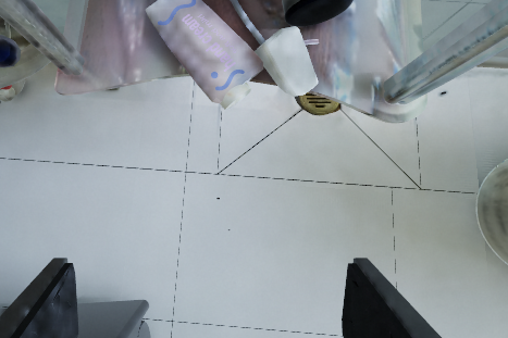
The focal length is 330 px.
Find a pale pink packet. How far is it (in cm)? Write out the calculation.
Location: (215, 48)
Edge pixels: (181, 64), (228, 25)
Span in pixels = sqrt((228 - 181)**2 + (64 - 25)**2) = 61 px
True span ~ 6.3 cm
Distance = focal length * true span / span in pixels = 330 * 6.3 / 61 = 34.1 cm
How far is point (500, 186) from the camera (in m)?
0.66
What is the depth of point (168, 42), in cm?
33.2
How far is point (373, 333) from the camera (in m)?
0.08
